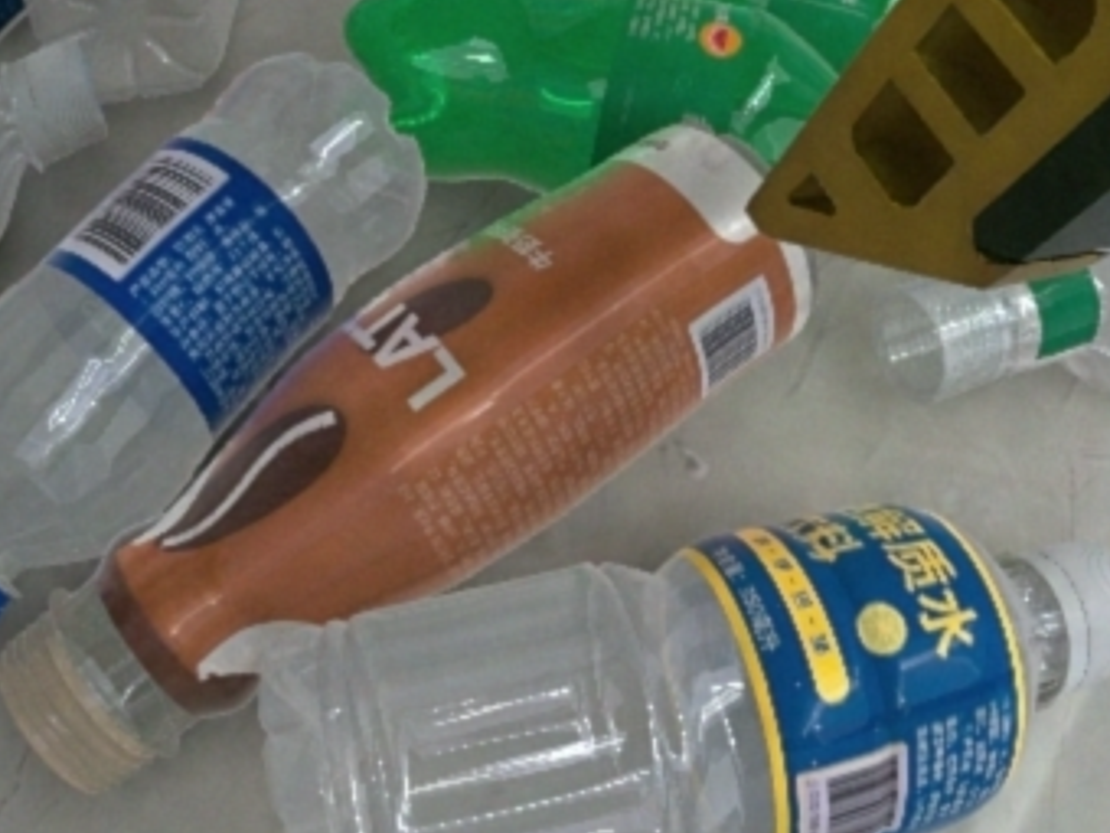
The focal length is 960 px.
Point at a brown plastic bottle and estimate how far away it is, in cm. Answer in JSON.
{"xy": [429, 393], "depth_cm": 16.2}
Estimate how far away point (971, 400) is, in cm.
25.2
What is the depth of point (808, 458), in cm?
23.4
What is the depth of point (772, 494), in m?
0.228
